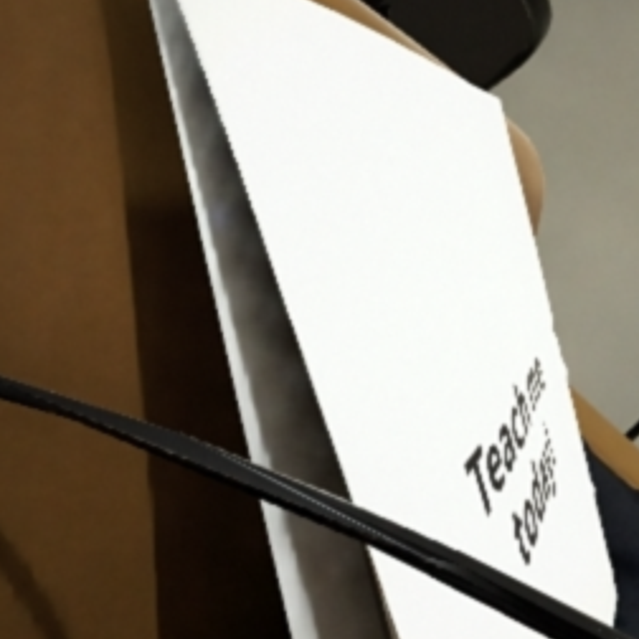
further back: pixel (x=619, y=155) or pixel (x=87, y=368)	Pixel (x=619, y=155).
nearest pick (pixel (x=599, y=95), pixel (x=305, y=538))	Pixel (x=305, y=538).
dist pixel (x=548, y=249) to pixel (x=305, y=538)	1695mm.
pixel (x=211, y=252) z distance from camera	118mm.
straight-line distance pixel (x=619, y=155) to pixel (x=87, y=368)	1720mm.
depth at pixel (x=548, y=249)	1653mm.
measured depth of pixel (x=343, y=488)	132mm.
